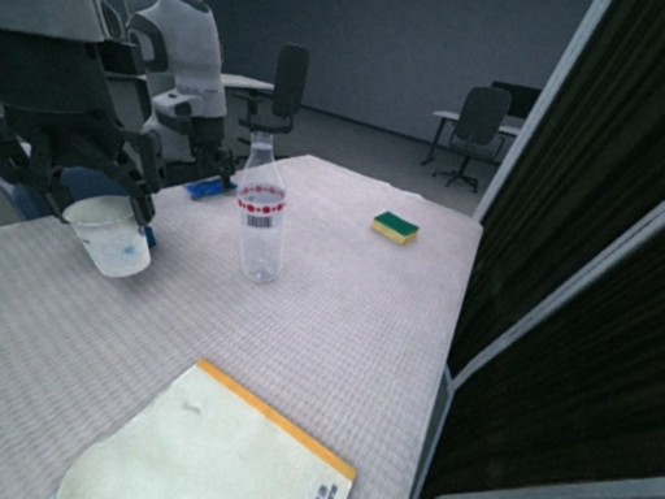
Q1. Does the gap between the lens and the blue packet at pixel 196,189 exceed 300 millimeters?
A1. yes

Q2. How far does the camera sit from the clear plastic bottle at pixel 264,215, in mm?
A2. Around 331 millimeters.

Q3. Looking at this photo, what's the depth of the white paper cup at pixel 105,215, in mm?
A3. Somewhere near 305 millimeters.

